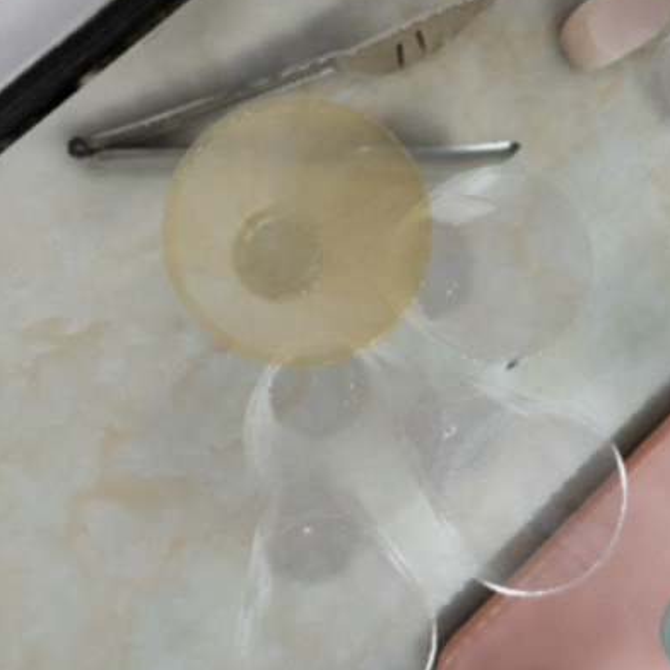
Q: Can you tell how far the spot at (x=499, y=53) is from the camera? [cm]
A: ~29.2 cm
Q: Please report the distance between the lens and the yellow glass at (x=258, y=211). [cm]
A: ~26.6 cm
Q: the spot at (x=416, y=125) further than 10 cm from cam
Answer yes or no.
A: Yes
Q: How far is the clear glass at (x=522, y=484) from where the picture was taken? [cm]
A: ~28.8 cm
Q: How far are the clear glass at (x=522, y=484) and the spot at (x=144, y=505) from each other? [cm]
A: ~21.1 cm
Q: distance camera the spot at (x=587, y=67)
[cm]
A: ~29.6 cm
